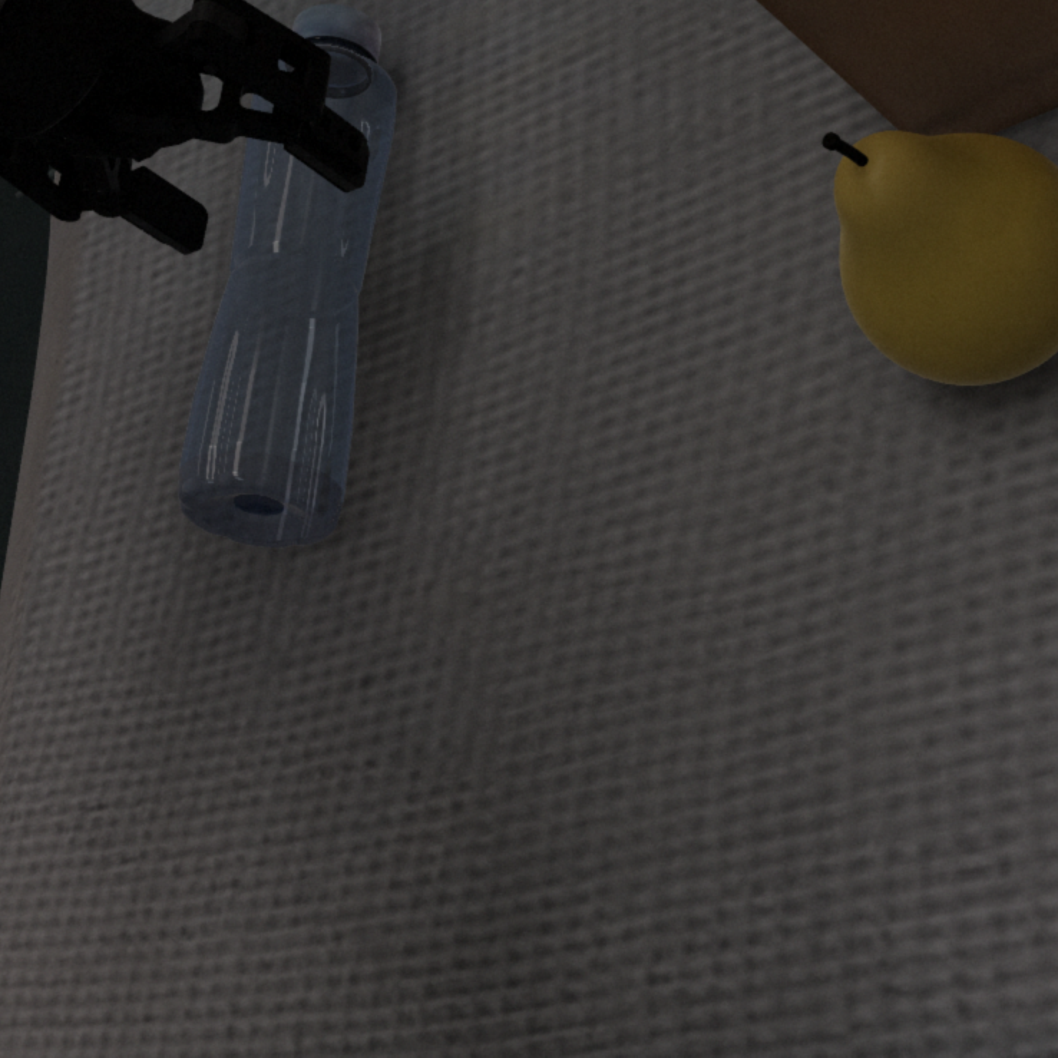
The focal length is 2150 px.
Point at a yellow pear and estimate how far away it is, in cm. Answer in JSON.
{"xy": [1002, 244], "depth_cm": 60.6}
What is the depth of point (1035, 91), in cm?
67.9
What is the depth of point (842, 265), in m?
0.641
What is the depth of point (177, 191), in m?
0.882
